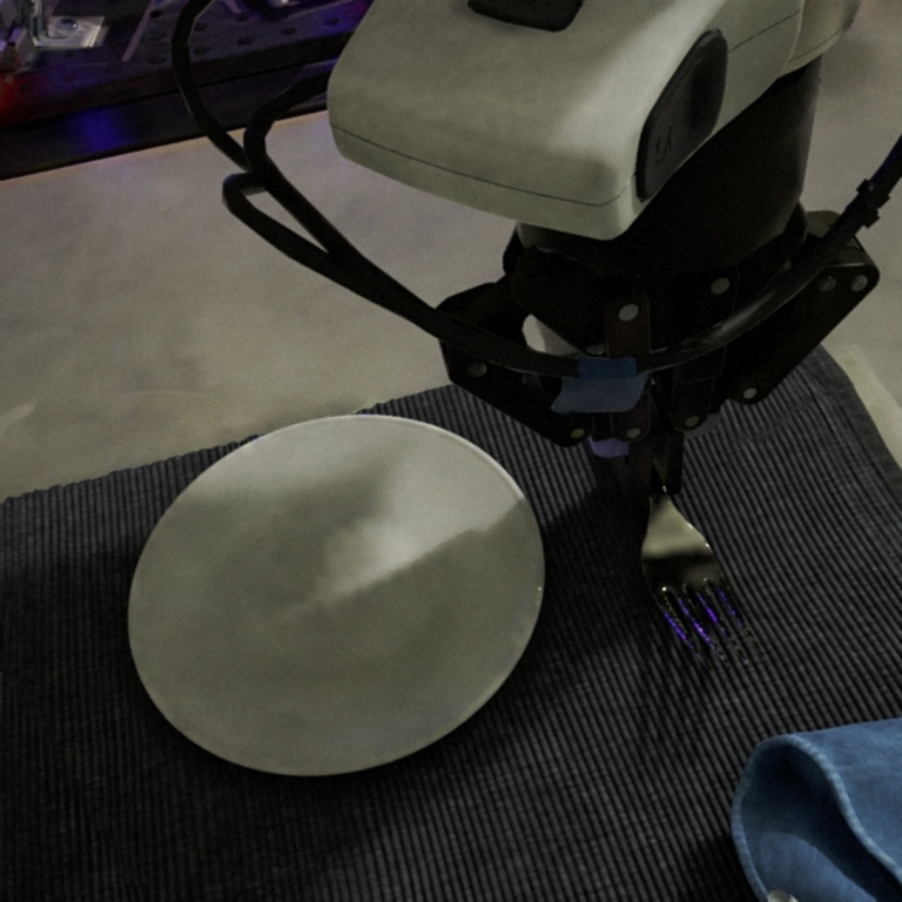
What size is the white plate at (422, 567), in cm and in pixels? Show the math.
Actual span ~ 13.9 cm
Edge pixels: (134, 662), (537, 527)
Span in the image = sqrt((537 - 134)**2 + (662 - 527)**2) = 425 px
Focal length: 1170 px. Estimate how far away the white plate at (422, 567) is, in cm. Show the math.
Depth = focal length * actual span / span in the image = 1170 * 13.9 / 425 = 38.3 cm
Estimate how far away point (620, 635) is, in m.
0.380
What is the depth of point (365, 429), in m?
0.430
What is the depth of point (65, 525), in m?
0.436
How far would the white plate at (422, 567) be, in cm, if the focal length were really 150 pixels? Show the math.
Depth = focal length * actual span / span in the image = 150 * 13.9 / 425 = 4.9 cm
